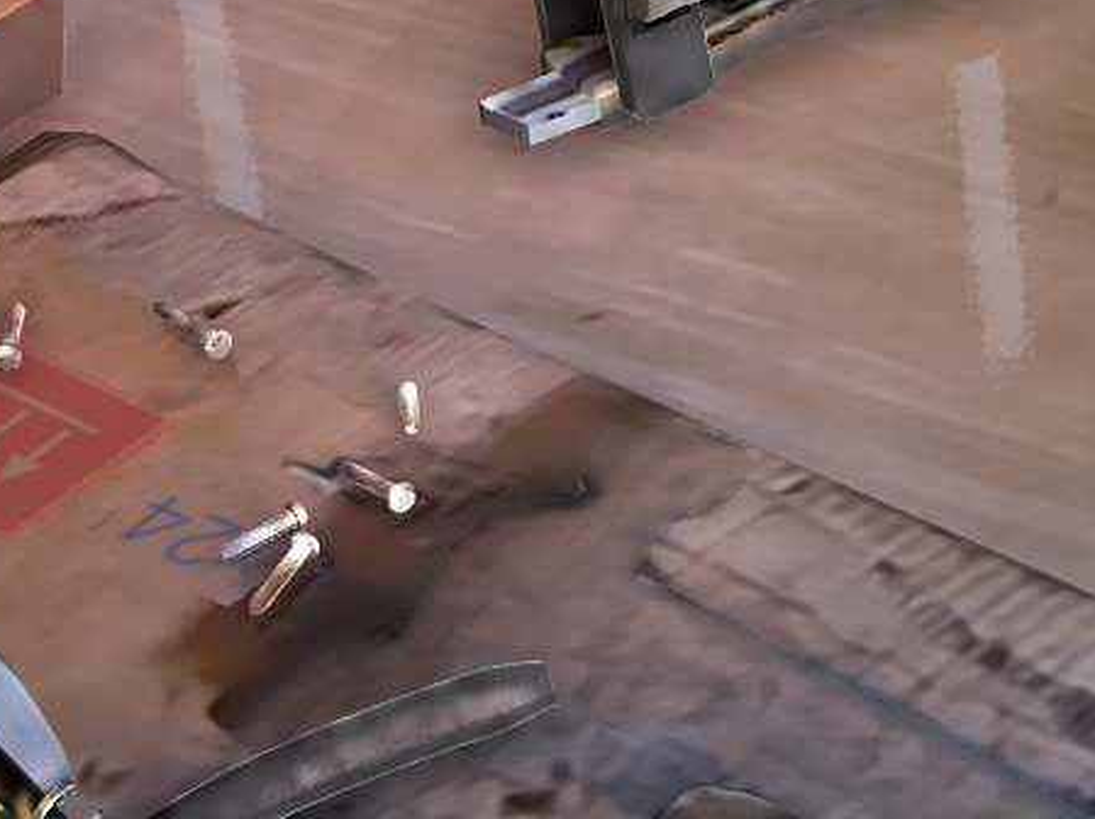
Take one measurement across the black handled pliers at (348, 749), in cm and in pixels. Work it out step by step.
Physical span ≈ 1.3 cm
Endpoints: (337, 721), (362, 784)
Span in the image = √((362 - 337)² + (784 - 721)²) = 68 px
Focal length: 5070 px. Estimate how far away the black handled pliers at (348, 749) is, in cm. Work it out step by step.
Distance from the camera = focal length · physical span / span in the image = 5070 · 1.3 / 68 = 96.9 cm
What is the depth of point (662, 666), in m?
0.983
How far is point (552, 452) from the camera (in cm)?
104.9
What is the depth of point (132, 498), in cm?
105.5
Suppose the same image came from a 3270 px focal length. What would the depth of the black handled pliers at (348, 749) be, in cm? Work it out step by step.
Distance from the camera = focal length · physical span / span in the image = 3270 · 1.3 / 68 = 62.5 cm
